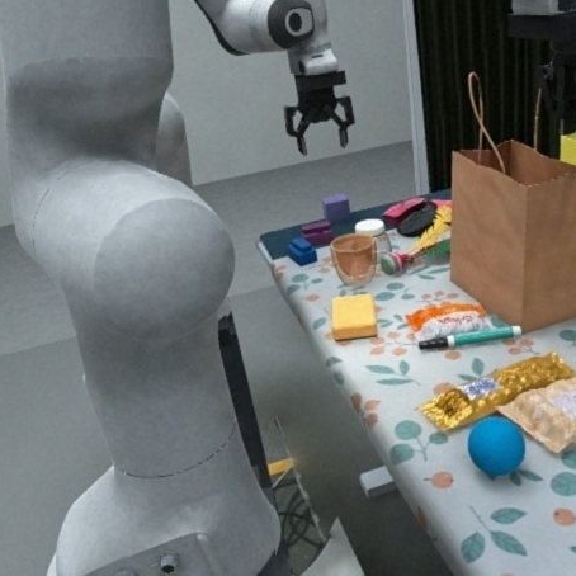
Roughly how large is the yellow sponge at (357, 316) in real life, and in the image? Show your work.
Real span ~ 6.8 cm
Edges: (331, 320), (375, 315)
Span in the image = sqrt((375 - 331)**2 + (320 - 315)**2) = 44 px
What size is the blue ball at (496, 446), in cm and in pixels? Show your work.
Real span ~ 5.8 cm
Edges: (496, 417), (496, 475)
Span in the image = 475 - 417 = 58 px
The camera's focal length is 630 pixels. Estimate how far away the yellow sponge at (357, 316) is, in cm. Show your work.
Depth = focal length * real span / span in the image = 630 * 6.8 / 44 = 97.4 cm
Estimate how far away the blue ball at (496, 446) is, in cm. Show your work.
Depth = focal length * real span / span in the image = 630 * 5.8 / 58 = 63.0 cm
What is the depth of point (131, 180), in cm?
39.9
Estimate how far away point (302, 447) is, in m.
1.83
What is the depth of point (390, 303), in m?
1.04
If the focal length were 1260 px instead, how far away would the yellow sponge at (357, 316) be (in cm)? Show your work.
Depth = focal length * real span / span in the image = 1260 * 6.8 / 44 = 194.7 cm
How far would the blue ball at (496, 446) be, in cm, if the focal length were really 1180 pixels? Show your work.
Depth = focal length * real span / span in the image = 1180 * 5.8 / 58 = 118.0 cm
